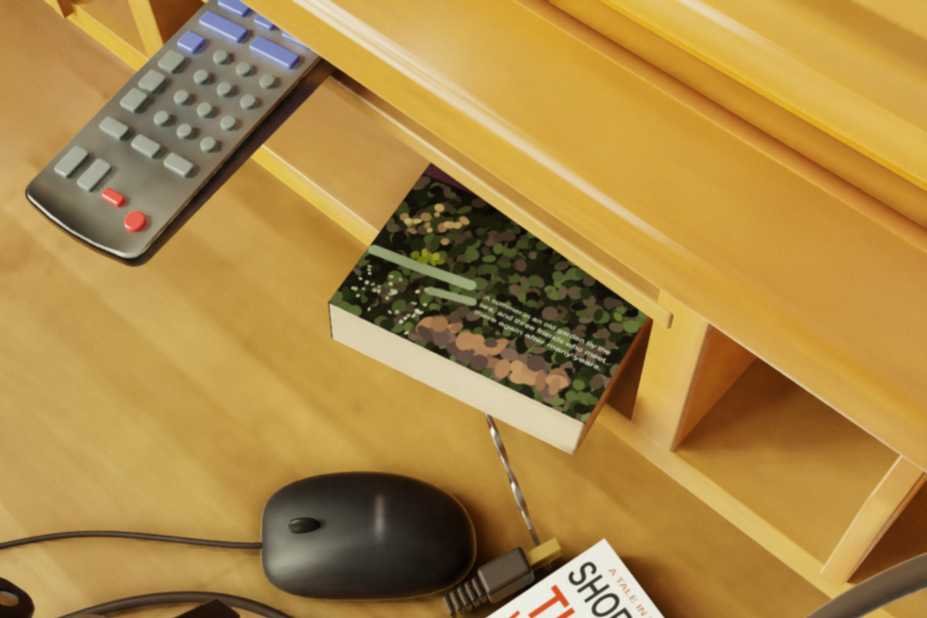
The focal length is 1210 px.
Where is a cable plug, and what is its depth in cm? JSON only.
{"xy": [498, 580], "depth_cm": 54.8}
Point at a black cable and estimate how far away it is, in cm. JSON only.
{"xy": [857, 600], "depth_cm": 23.6}
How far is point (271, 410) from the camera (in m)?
0.62
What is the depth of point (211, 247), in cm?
67.8
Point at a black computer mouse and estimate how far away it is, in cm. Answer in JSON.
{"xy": [392, 549], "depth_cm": 55.3}
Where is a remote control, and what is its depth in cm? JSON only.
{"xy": [203, 74], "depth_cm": 39.8}
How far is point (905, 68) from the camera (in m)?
0.18
